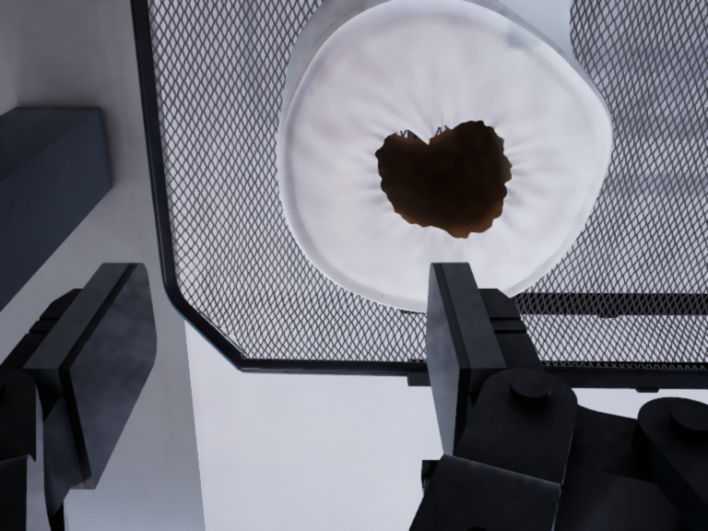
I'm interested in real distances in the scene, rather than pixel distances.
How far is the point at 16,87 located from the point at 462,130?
108.8cm

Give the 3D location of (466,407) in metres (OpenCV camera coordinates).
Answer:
(0.016, 0.020, 0.100)

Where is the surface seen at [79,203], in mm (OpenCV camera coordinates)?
(-422, -96, 1084)

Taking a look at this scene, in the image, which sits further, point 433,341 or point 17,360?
point 433,341

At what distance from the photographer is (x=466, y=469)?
0.071m

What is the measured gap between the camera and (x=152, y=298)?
1.334 meters

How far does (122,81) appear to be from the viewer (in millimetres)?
1153

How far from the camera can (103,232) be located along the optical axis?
1.274 meters

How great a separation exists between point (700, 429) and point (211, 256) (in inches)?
10.61

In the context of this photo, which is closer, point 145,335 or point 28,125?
point 145,335

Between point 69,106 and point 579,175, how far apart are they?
1136 mm

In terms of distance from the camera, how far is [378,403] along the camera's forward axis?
0.503 meters

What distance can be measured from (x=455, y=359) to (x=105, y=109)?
118.7 cm

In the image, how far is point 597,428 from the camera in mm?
92

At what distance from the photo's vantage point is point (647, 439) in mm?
83

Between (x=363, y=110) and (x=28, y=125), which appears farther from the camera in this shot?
(x=28, y=125)

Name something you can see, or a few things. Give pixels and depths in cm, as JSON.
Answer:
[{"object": "black mesh file tray", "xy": [171, 281], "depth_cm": 33.1}, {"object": "file tray rack", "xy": [595, 381], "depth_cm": 31.3}]

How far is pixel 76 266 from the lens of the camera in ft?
4.280
